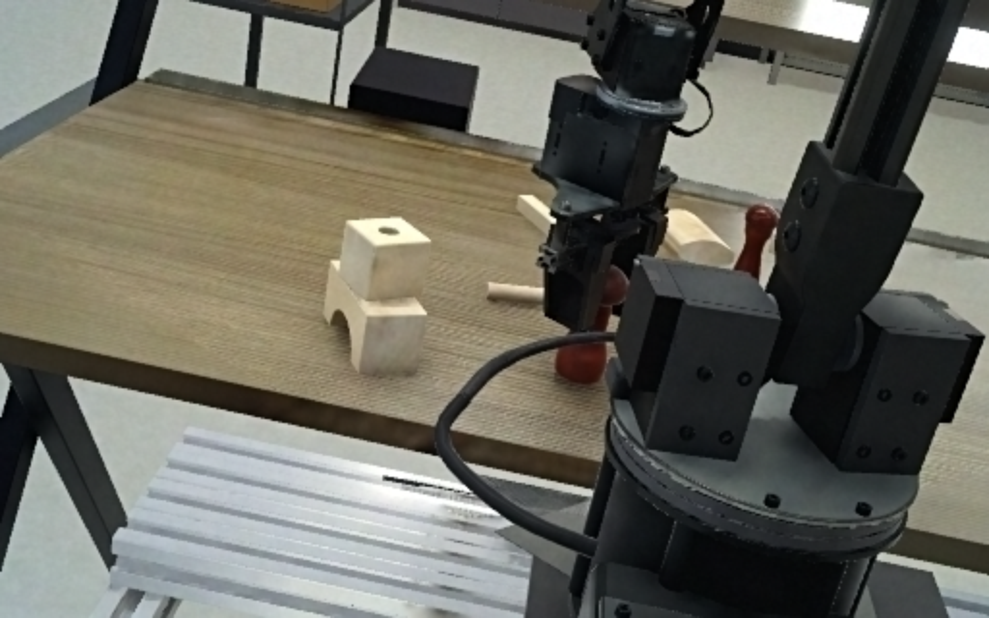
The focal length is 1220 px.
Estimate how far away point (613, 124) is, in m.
0.528
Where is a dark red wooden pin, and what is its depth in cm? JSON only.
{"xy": [748, 261], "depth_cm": 65.7}
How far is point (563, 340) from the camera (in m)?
0.427
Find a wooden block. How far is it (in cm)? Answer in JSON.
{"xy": [400, 331], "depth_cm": 55.1}
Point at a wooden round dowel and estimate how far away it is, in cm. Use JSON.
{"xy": [507, 294], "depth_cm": 65.1}
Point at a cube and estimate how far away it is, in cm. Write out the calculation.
Pixel: (379, 252)
Edge pixels: (339, 259), (428, 259)
Size in pixels = 428 - 339 = 89 px
True size ≈ 4.1 cm
Distance from the camera = focal length · true size / size in pixels = 1220 · 4.1 / 89 = 56.2 cm
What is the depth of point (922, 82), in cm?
31.3
